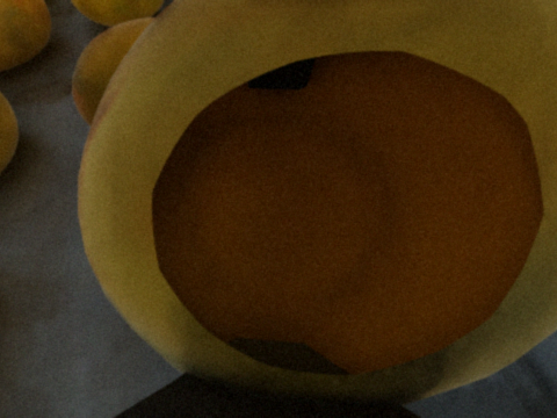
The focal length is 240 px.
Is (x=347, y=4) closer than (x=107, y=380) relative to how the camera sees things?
Yes

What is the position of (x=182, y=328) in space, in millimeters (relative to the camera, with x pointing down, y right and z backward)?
(8, -7, -16)

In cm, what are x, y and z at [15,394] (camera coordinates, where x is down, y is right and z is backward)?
(5.5, -7.8, -6.1)

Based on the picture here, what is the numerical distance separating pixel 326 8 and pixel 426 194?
4.3 cm

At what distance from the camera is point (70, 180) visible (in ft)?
0.315

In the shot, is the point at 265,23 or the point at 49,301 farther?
the point at 49,301

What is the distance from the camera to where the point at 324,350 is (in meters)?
0.037

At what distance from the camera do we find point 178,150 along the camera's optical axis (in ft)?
0.191

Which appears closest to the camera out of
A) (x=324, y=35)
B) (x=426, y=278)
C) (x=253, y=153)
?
(x=324, y=35)

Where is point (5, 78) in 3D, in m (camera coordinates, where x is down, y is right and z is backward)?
(-0.085, -0.179, -0.133)

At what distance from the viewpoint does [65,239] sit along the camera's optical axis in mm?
83

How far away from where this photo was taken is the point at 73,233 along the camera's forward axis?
84 mm

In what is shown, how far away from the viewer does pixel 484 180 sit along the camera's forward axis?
4.2cm

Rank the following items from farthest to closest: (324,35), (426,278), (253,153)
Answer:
(253,153)
(426,278)
(324,35)

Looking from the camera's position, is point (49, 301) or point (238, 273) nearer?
point (238, 273)

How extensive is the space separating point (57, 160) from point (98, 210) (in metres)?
0.124

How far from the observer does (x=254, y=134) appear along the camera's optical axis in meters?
0.065

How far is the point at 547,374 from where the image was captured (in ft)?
0.216

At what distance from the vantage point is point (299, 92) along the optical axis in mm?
66

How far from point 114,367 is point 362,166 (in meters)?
0.089

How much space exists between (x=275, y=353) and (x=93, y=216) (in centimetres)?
2.6

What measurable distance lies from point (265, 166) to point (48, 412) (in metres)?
0.092

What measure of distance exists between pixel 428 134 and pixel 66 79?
19.1cm
